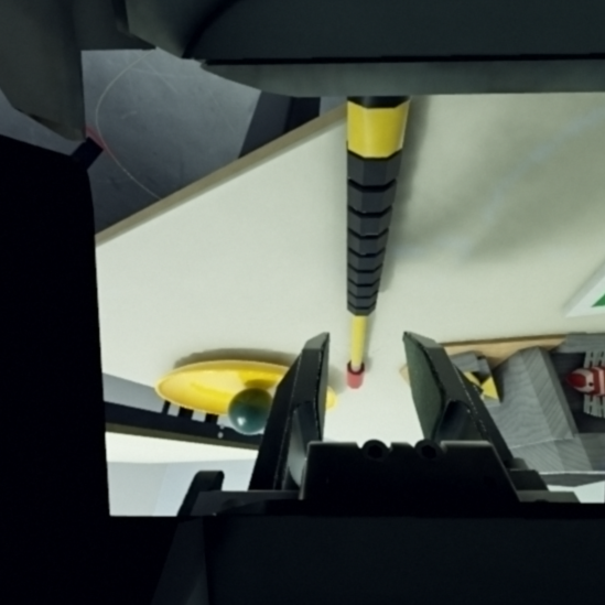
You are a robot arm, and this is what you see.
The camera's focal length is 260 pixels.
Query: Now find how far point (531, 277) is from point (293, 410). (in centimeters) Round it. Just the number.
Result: 16
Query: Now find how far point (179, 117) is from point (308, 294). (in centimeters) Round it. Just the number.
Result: 93
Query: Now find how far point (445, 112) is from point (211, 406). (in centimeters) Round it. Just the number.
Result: 39
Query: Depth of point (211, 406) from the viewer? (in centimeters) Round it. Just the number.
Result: 37
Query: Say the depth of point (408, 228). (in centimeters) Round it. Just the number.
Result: 12
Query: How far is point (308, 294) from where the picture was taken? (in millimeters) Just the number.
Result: 172
